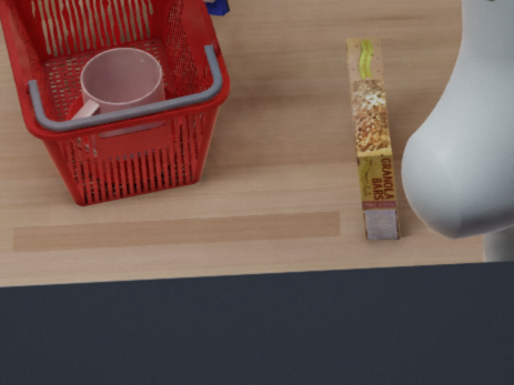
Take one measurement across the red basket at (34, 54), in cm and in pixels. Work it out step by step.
True size ≈ 20.2 cm
Edge pixels: (15, 83), (216, 36)
Size in pixels = √((216 − 15)² + (83 − 36)²) = 206 px
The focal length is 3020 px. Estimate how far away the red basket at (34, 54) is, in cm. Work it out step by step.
Depth = focal length × true size / size in pixels = 3020 × 20.2 / 206 = 296.1 cm
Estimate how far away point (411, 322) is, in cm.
204.1
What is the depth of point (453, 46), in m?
3.134
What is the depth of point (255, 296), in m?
2.064
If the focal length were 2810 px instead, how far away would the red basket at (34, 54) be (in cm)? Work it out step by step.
Depth = focal length × true size / size in pixels = 2810 × 20.2 / 206 = 275.5 cm
